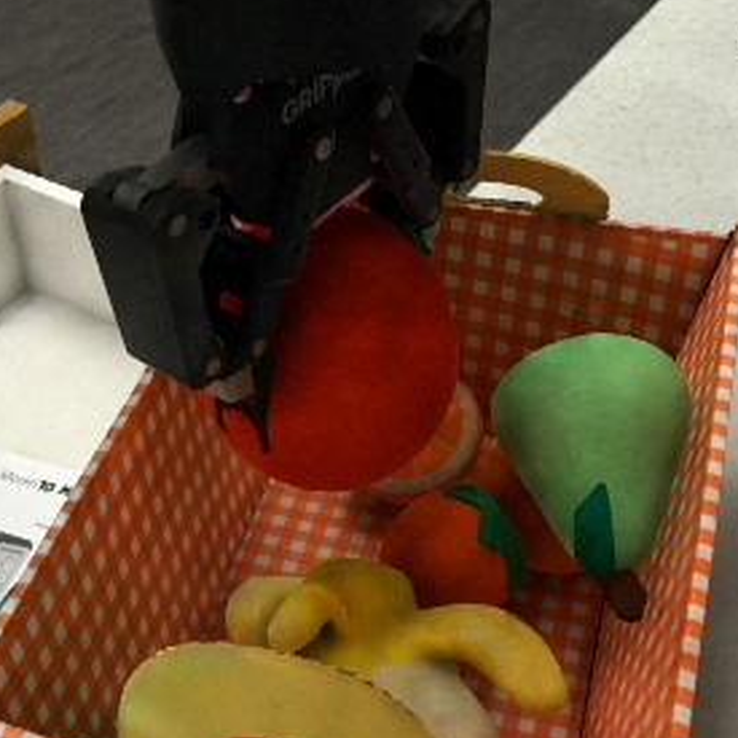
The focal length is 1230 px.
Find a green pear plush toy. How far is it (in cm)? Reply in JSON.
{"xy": [575, 465], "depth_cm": 38.7}
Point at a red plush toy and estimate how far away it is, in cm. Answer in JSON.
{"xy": [387, 390], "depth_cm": 35.0}
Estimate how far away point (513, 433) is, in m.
0.407
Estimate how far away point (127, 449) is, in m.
0.389
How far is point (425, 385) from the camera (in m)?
0.356
